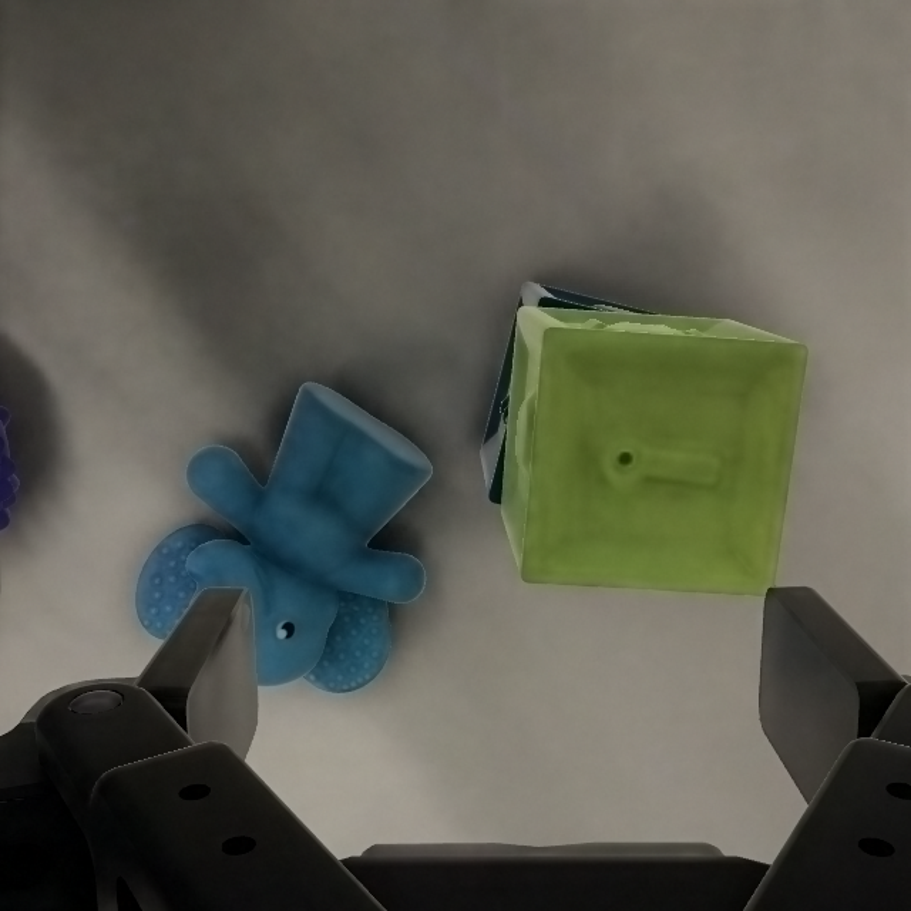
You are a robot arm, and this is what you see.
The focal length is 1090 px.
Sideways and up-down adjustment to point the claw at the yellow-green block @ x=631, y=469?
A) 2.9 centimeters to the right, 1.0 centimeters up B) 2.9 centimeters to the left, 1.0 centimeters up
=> A) 2.9 centimeters to the right, 1.0 centimeters up
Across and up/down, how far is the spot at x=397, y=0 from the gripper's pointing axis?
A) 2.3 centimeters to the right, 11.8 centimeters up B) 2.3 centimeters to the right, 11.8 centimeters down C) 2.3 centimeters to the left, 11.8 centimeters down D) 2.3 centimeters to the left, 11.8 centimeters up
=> D) 2.3 centimeters to the left, 11.8 centimeters up
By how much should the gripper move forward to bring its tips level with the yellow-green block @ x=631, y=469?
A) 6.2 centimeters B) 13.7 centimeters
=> A) 6.2 centimeters
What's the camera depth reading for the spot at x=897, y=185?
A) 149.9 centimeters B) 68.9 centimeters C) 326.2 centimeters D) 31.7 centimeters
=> D) 31.7 centimeters
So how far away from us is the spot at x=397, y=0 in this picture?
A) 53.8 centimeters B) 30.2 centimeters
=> B) 30.2 centimeters
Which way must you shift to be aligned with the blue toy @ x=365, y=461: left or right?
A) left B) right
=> A) left
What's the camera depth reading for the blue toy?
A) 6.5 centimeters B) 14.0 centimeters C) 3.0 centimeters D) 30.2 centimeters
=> D) 30.2 centimeters
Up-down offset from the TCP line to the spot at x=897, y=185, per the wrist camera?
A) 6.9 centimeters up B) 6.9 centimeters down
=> A) 6.9 centimeters up
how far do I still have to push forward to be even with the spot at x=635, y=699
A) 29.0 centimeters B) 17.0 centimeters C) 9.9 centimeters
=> B) 17.0 centimeters
